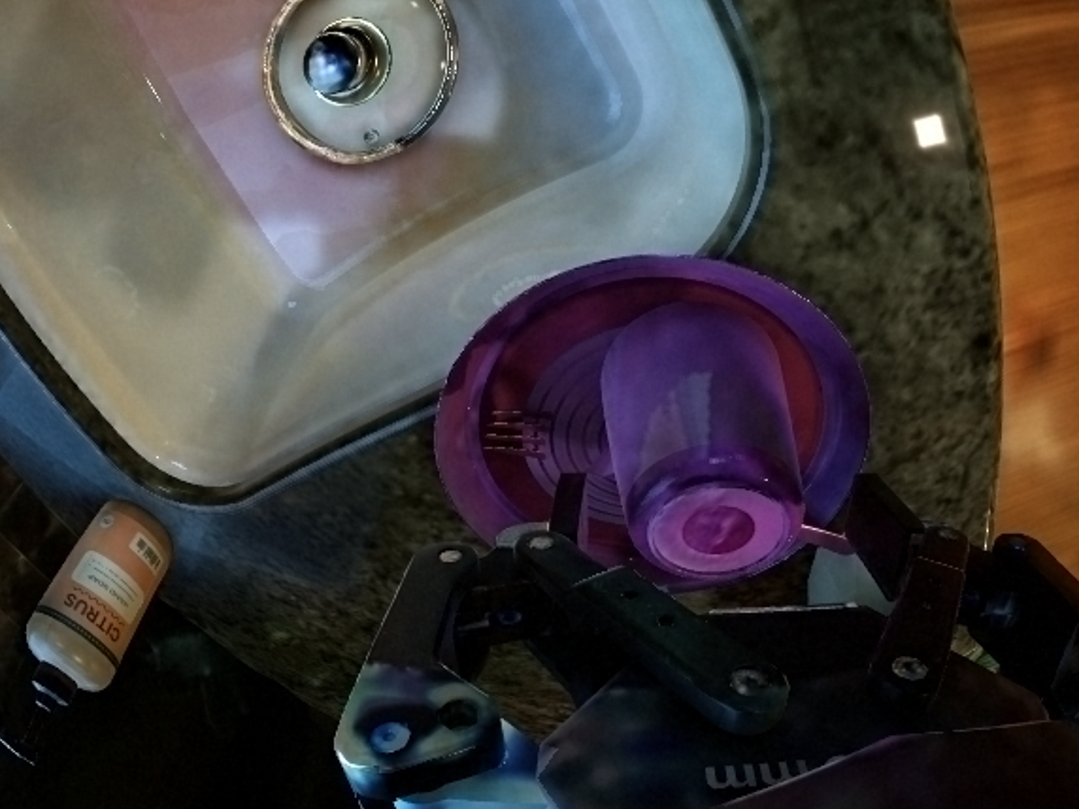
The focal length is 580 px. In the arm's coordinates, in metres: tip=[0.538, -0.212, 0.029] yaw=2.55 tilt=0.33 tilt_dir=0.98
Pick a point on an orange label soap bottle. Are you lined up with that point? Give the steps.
Orange label soap bottle: pixel (91, 604)
Spot straight below the gripper: (692, 366)
Offset right in the picture ≈ -0.341 m
Offset up in the picture ≈ -0.100 m
Picture right, in the arm's axes = (cos(yaw), sin(yaw)) = (cos(2.55), sin(2.55)) = (-0.830, 0.558)
Picture up, in the arm's axes = (-sin(yaw), cos(yaw)) = (-0.558, -0.830)
Move = offset right · picture right + offset up · picture up = -0.341 · (-0.830, 0.558) + (-0.100) · (-0.558, -0.830) = (0.339, -0.107) m
Target = tip + move = (0.538, -0.212) + (0.339, -0.107) = (0.877, -0.319) m
Distance to move = √(0.339² + (-0.107)²) = 0.355 m
Lined up (within 0.02 m)? 0.355 ≥ 0.02, so no
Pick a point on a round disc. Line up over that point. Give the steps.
Round disc: pixel (340, 76)
Spot straight below the gripper: (692, 366)
Offset right in the picture ≈ -0.205 m
Offset up in the picture ≈ 0.121 m
Picture right, in the arm's axes = (cos(yaw), sin(yaw)) = (cos(2.55), sin(2.55)) = (-0.830, 0.558)
Picture up, in the arm's axes = (-sin(yaw), cos(yaw)) = (-0.558, -0.830)
Move = offset right · picture right + offset up · picture up = -0.205 · (-0.830, 0.558) + 0.121 · (-0.558, -0.830) = (0.103, -0.215) m
Target = tip + move = (0.538, -0.212) + (0.103, -0.215) = (0.641, -0.427) m
Distance to move = √(0.103² + (-0.215)²) = 0.238 m
Lined up before the move (within 0.02 m)? 0.238 ≥ 0.02, so no
